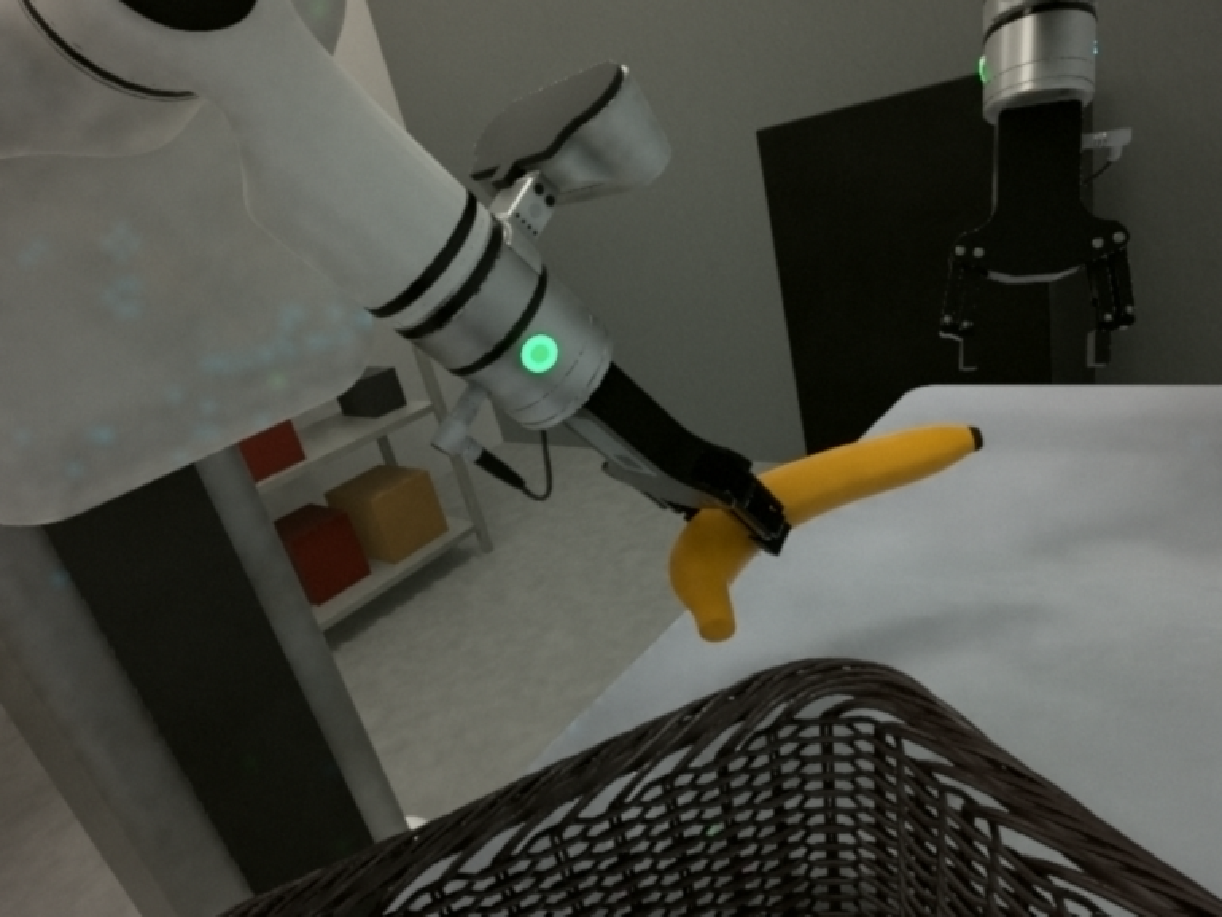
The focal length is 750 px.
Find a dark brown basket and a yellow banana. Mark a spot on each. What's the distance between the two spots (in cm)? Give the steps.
Dark brown basket: at (1022, 795), depth ≈ 21.4 cm
Yellow banana: at (848, 481), depth ≈ 40.4 cm
Difference in the image plane ≈ 8.5 cm
Depth difference = 40.4 - 21.4 = 19.0 cm
Distance = √(difference in the image plane² + depth difference²) = √(8.5² + 19.0²) = 20.8 cm
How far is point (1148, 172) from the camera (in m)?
1.604
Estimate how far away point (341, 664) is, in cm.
202.8
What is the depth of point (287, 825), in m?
0.551
